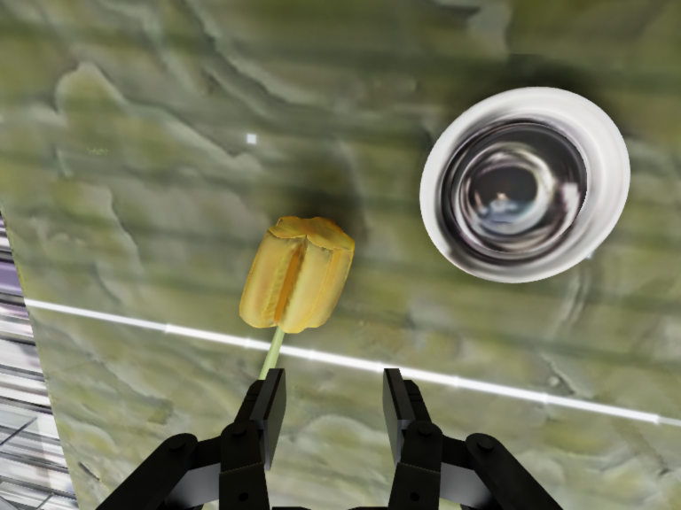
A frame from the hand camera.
Who's farther from the camera here, the surface at (x=141, y=212) or the surface at (x=425, y=48)? -> the surface at (x=141, y=212)
At what distance from the camera does the surface at (x=136, y=375) appear? -> about 298 mm
Camera distance of the surface at (x=335, y=168)? -> about 213 mm
Please estimate how far the surface at (x=402, y=21) lies from the surface at (x=141, y=212). -> about 206 mm
What's the camera depth reading for the surface at (x=402, y=21)? -> about 183 mm
What's the range from the camera to the surface at (x=229, y=149)? -> about 220 mm
Find the depth of the surface at (x=568, y=360). -> about 231 mm
Quick check: how far is the surface at (x=568, y=360) from the surface at (x=229, y=149)? -> about 262 mm
